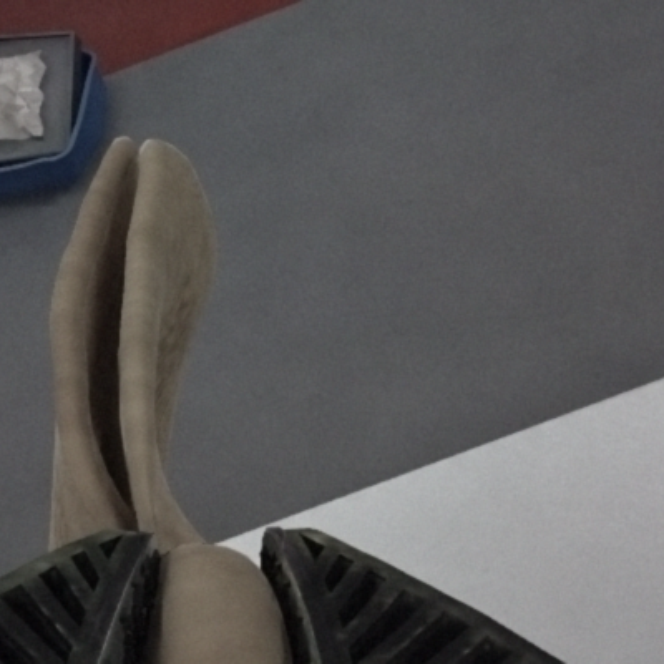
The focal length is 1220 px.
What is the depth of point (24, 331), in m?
1.815
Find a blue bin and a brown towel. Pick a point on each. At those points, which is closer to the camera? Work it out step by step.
Blue bin: pixel (27, 131), depth ≈ 199.2 cm
Brown towel: pixel (145, 243), depth ≈ 13.6 cm
Comparison: 13.6 < 199.2
Answer: brown towel
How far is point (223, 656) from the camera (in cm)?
8.0
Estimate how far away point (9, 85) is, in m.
1.999
